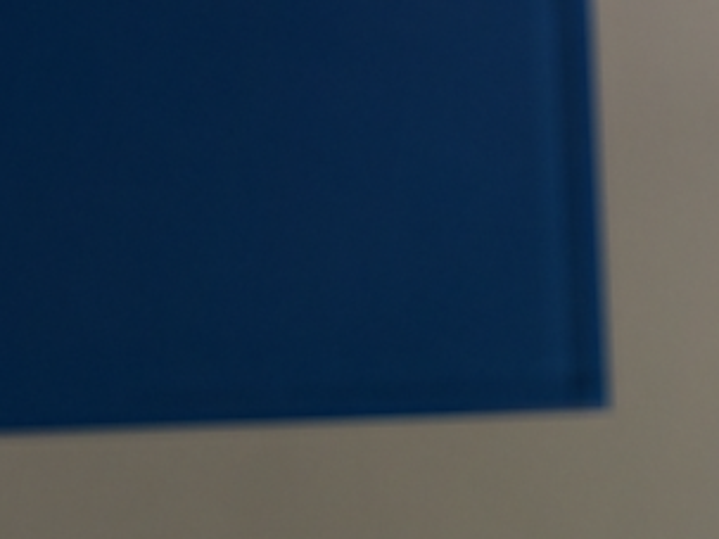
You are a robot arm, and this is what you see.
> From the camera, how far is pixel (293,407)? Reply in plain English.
Roughly 0.069 m from the viewpoint.
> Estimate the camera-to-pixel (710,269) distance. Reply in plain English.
It's about 0.063 m away.
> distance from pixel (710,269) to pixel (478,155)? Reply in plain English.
Best guess: 0.014 m.
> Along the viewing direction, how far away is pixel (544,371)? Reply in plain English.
Around 0.065 m.
